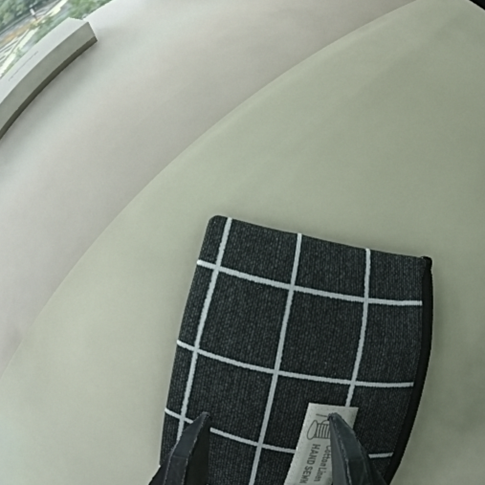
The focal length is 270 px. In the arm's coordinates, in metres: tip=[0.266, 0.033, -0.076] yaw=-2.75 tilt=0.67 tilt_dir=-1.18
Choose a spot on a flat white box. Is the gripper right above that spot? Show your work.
Flat white box: at (20, 88)
Going straight down, the gripper lands at: (274, 408)
Error right in the image: about -0.293 m
Error up in the image: about 0.254 m
Image right, in the arm's axes = (cos(yaw), sin(yaw)) = (cos(-2.75), sin(-2.75)) = (-0.924, -0.382)
Image up, in the arm's axes = (-sin(yaw), cos(yaw)) = (0.382, -0.924)
Move = error right * image right + error up * image up = -0.293 * (-0.924, -0.382) + 0.254 * (0.382, -0.924) = (0.368, -0.123) m
New position = tip + move = (0.266, 0.033) + (0.368, -0.123) = (0.634, -0.090) m
Length of the move = sqrt(0.368^2 + (-0.123)^2) = 0.388 m
Lined up (within 0.02 m)? 0.388 >= 0.02, so no
